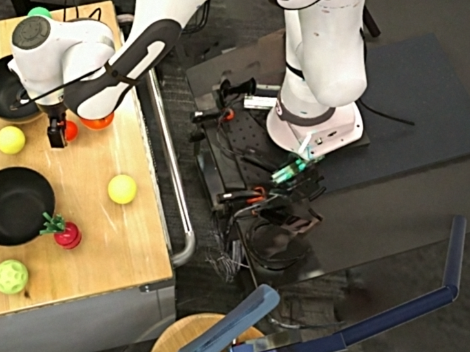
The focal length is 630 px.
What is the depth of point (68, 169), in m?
1.38
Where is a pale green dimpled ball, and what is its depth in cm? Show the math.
Pixel: (10, 279)
Opposite edges: (10, 259), (10, 293)
Apparent size = 293 - 259 = 34 px
Physical size ≈ 6.5 cm
Distance = focal length × physical size / apparent size = 630 × 6.5 / 34 = 120.4 cm
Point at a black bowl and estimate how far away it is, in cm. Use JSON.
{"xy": [7, 212], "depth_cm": 133.6}
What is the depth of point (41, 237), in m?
1.31
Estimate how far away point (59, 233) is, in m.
1.26
